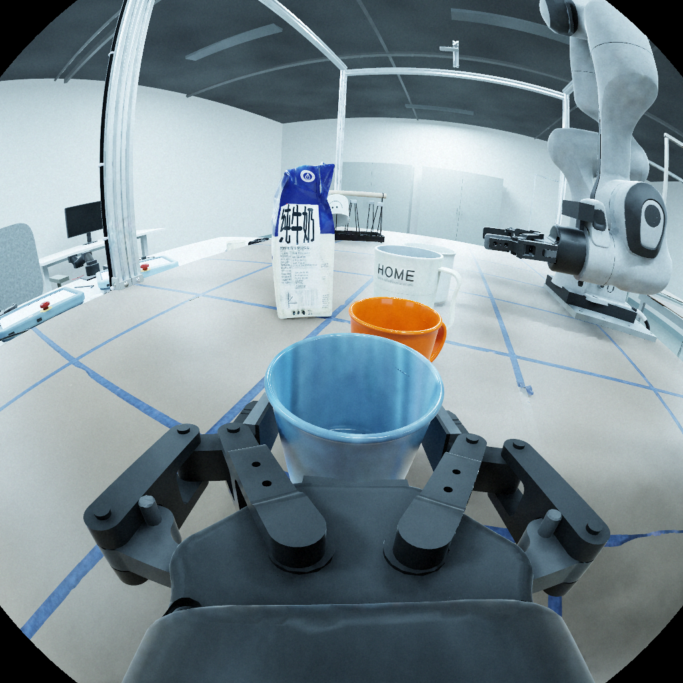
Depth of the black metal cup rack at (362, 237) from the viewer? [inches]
40.1
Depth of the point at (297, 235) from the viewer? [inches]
13.2
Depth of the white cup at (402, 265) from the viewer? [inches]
12.1
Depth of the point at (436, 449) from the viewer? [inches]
4.6
